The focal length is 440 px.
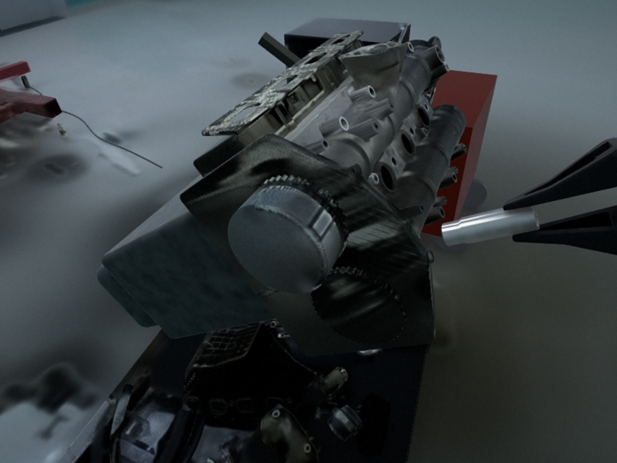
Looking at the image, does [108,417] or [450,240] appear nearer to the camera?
[450,240]

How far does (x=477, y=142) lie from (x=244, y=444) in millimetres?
1126

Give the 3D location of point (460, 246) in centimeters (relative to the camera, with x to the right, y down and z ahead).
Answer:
(52.7, 5.1, 154.4)

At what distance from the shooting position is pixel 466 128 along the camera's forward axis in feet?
3.94

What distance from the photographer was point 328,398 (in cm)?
102.6

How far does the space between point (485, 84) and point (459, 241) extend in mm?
1306

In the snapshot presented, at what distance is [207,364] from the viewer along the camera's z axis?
1024 mm

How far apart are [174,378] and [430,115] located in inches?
33.55

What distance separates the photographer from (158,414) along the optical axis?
1.00 meters

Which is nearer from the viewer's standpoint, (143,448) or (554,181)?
(554,181)

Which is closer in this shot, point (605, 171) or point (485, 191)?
point (605, 171)

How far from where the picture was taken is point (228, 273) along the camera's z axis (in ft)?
1.62

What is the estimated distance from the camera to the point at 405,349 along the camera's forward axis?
44.39 inches

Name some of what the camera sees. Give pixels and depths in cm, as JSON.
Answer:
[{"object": "silver deep socket", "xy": [516, 218], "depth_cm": 30.6}, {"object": "black boxy engine component", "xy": [247, 366], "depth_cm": 100.6}, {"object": "brown cast housing", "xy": [279, 441], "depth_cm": 88.2}]

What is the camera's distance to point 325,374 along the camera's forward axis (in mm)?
1077

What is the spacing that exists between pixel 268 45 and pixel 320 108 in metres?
0.38

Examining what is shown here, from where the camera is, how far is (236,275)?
0.49 meters

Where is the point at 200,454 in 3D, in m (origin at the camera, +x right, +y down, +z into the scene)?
(-0.226, 0.468, 0.930)
